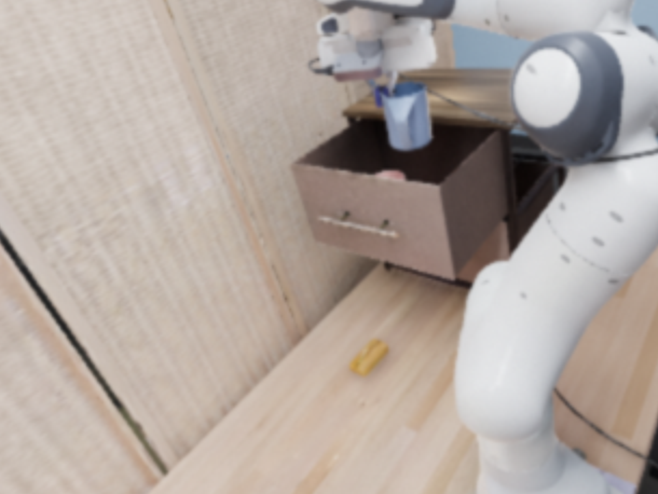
The point at column 527, row 225 or the blue cup at column 410, row 132, which one's closer? The blue cup at column 410, row 132
What depth would a depth sensor at the camera report for the point at column 488, row 348? No need to be exact. 56cm
Is it the point at column 538, row 210 or the point at column 482, row 300 that's closer to the camera? The point at column 482, row 300
Estimate how far from the lens the point at column 570, row 158 is. No need to be exact. 44cm
what is distance between the point at column 495, row 344 and the blue cup at column 410, row 132
No need to be exact. 44cm
Could you estimate how much farther the point at column 464, row 87 is from the camera than the point at column 495, row 344? No need to be exact. 57cm
